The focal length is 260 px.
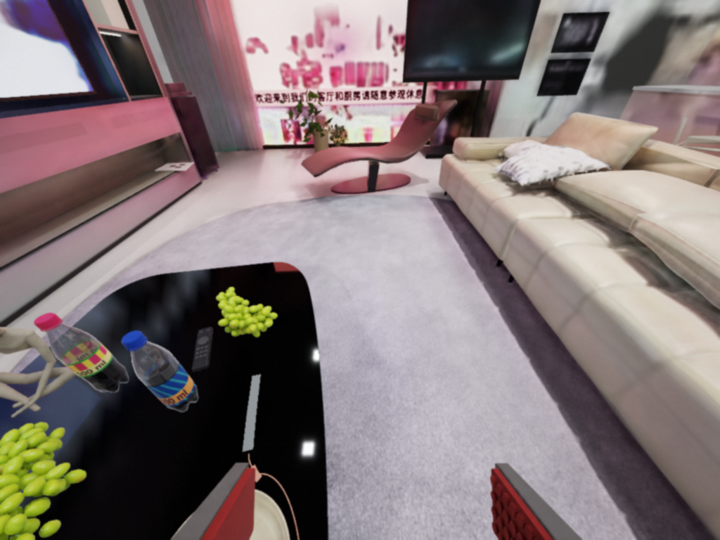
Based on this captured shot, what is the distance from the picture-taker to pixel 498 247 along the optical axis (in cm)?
154.8

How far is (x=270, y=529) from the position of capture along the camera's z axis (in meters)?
0.425

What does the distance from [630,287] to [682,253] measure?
198 millimetres

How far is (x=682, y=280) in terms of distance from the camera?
0.924 metres

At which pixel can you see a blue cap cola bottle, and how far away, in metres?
[161, 367], 0.495 metres

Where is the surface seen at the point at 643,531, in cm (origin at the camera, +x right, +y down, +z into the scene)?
(74.0, 68.5, 68.0)

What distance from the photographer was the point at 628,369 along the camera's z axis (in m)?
0.792

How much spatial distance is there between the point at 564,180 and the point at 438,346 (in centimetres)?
123.6

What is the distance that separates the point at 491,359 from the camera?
109.2 centimetres

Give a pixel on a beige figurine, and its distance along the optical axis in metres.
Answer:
(23, 339), 0.577 metres

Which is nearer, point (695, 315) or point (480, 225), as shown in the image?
point (695, 315)

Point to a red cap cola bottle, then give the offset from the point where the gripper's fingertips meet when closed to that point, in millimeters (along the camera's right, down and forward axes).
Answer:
(66, 349), offset (-591, 75, 413)

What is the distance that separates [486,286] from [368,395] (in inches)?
35.95

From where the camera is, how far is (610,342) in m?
0.838

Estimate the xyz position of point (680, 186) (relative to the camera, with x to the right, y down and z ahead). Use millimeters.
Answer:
(1426, -370, 1156)

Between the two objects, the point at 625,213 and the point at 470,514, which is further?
the point at 625,213

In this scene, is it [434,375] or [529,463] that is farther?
[434,375]

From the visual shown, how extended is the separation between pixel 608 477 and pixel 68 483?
132.4cm

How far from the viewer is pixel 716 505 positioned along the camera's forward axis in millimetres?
618

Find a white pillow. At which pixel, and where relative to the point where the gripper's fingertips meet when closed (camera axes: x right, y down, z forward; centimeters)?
(539,169), offset (106.8, -68.5, 144.6)

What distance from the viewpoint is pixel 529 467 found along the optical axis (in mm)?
794
